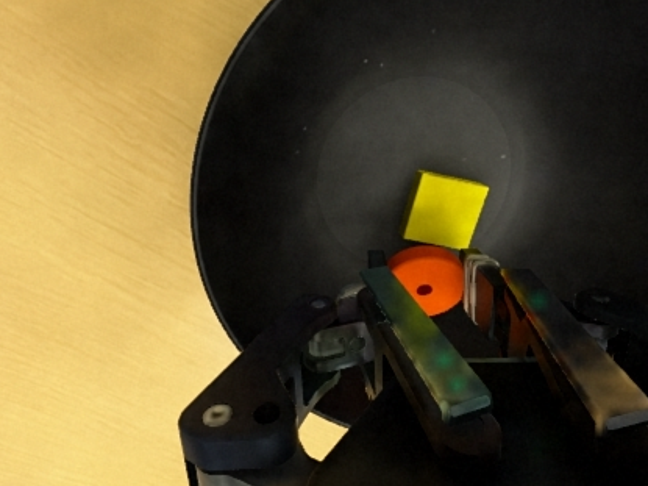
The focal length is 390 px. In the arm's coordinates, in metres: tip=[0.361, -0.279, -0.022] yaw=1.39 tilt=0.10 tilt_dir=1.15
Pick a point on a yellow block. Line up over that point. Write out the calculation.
Yellow block: at (453, 219)
Going straight down, the gripper lands at: (407, 251)
Error right in the picture ≈ 0.018 m
Error up in the picture ≈ 0.019 m
Picture right, in the arm's axes = (cos(yaw), sin(yaw)) = (cos(1.39), sin(1.39)) = (0.180, 0.984)
Picture up, in the arm's axes = (-sin(yaw), cos(yaw)) = (-0.984, 0.180)
Move = error right × picture right + error up × picture up = 0.018 × (0.180, 0.984) + 0.019 × (-0.984, 0.180) = (-0.015, 0.021) m
New position = tip + move = (0.361, -0.279) + (-0.015, 0.021) = (0.346, -0.258) m
Length of the move = √((-0.015)² + 0.021²) = 0.026 m
Already lined up (within 0.02 m)? 0.026 ≥ 0.02, so no
